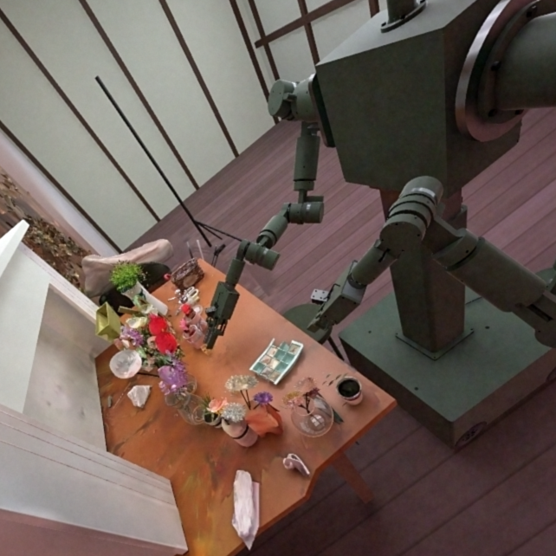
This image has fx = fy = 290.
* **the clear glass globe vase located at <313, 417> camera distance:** 65 cm
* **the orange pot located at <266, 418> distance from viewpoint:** 67 cm
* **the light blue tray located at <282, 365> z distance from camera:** 88 cm
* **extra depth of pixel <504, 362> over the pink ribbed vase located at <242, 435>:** 45 cm
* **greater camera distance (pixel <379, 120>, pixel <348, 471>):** Pixel <348, 471>
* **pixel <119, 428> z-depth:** 91 cm
